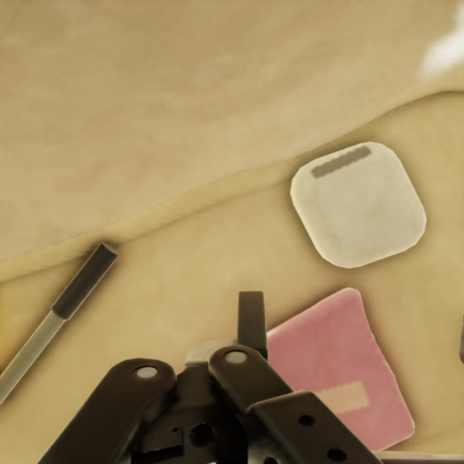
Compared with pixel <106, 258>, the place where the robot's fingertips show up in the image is lower.
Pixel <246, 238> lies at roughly 20.8 cm from the camera.
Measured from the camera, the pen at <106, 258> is 19.8 cm away.
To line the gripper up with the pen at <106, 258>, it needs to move 8.4 cm to the left.
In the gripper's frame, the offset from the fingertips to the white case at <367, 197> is 0.6 cm to the right, 3.0 cm up and 2.8 cm forward.
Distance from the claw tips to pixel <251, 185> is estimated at 6.5 cm.
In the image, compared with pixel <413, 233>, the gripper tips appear lower.
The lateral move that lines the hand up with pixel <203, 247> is 5.0 cm to the left.
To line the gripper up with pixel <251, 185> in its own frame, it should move 3.2 cm to the left and 3.0 cm up.
